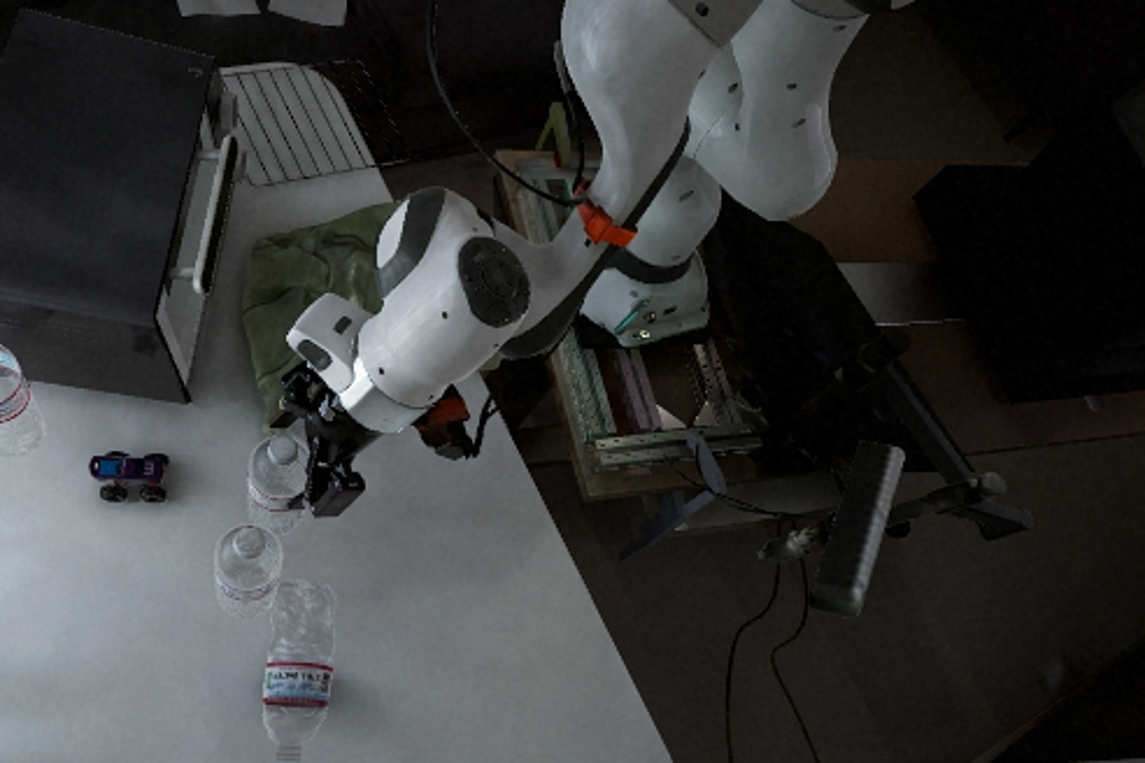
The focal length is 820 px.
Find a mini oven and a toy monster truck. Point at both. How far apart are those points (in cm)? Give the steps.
Mini oven: pixel (38, 257), depth ~ 77.5 cm
Toy monster truck: pixel (119, 468), depth ~ 88.2 cm
Difference across the image ~ 20.3 cm
Depth difference = 88.2 - 77.5 = 10.7 cm
Total distance = sqrt(difference across the image**2 + depth difference**2) = sqrt(20.3**2 + 10.7**2) = 22.9 cm
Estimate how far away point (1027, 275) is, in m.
1.405
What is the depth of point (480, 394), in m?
1.096
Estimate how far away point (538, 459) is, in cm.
175.7
